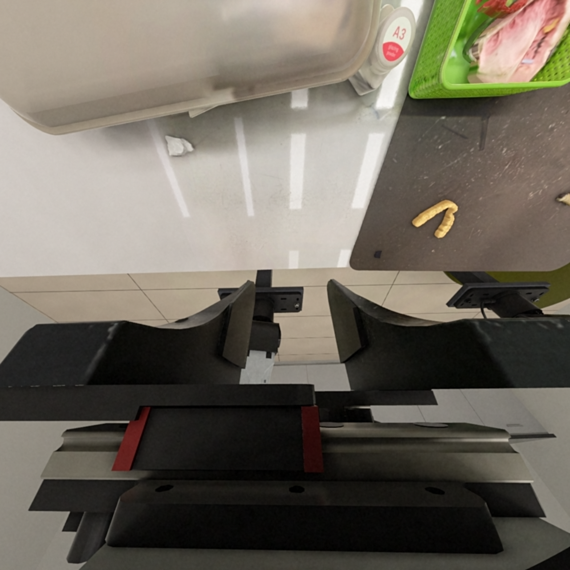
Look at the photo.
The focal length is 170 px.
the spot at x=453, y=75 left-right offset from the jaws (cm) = 18.7 to the right
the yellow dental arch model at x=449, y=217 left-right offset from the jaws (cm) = 27.9 to the right
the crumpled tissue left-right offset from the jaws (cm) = 14.8 to the left
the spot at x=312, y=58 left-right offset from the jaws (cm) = 1.8 to the right
